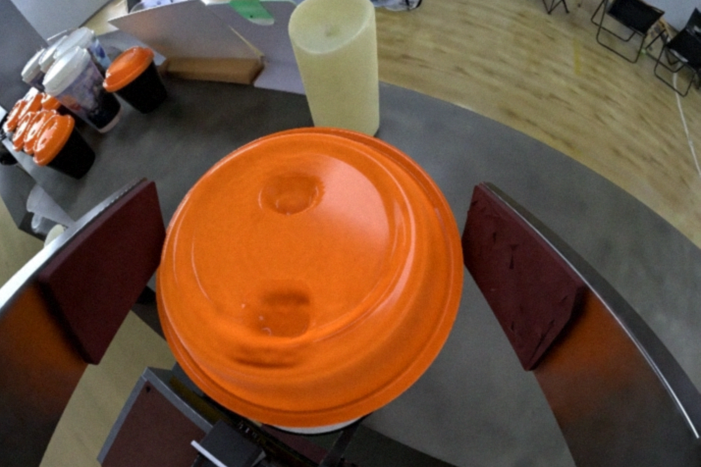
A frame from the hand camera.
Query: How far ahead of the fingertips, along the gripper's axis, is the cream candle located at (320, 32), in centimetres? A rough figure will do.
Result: 21 centimetres
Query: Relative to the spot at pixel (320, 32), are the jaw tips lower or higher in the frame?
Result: lower
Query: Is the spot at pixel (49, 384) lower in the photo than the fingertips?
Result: yes
